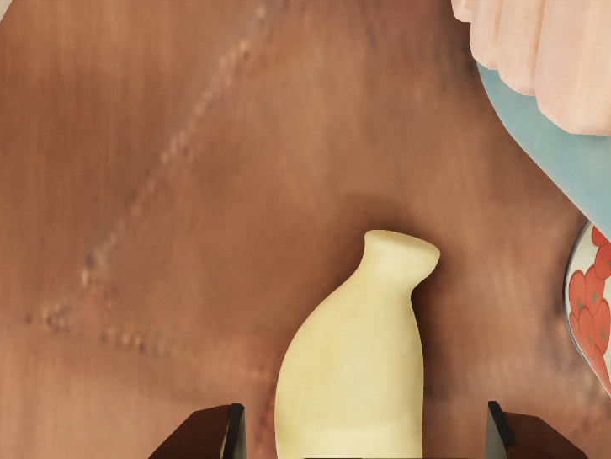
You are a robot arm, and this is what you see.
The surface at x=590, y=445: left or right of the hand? Right, as far as I can tell.
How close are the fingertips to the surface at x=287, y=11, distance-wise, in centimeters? About 9.6 centimeters straight-line.
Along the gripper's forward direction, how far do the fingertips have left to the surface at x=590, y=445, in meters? Estimated 0.029 meters.
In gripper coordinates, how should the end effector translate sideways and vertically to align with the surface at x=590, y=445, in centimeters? Move 5.9 centimeters to the right and 1.7 centimeters down.
